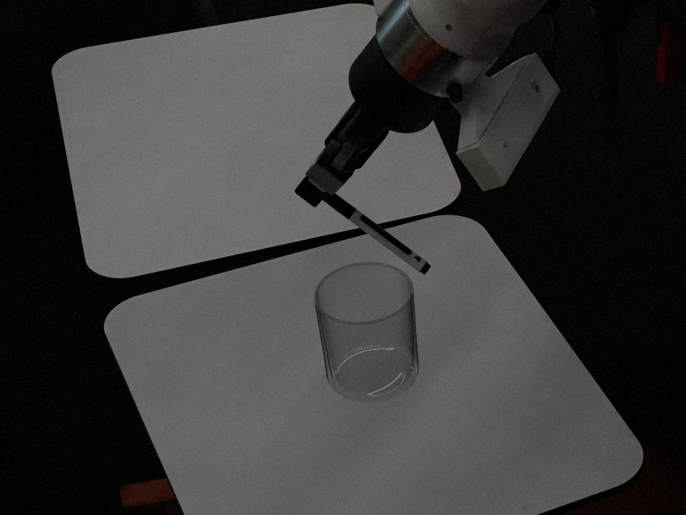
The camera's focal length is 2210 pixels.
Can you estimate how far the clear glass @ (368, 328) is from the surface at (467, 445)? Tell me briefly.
Just about 0.12 metres.
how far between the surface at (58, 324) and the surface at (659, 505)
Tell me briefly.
Best guess: 0.88 metres.
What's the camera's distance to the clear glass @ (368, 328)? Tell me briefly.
I'd estimate 1.78 metres.
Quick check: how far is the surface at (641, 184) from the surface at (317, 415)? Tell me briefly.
That's roughly 1.39 metres.
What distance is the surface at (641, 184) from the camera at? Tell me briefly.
The depth is 3.12 metres.
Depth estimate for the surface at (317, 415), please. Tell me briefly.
Its depth is about 1.82 metres.
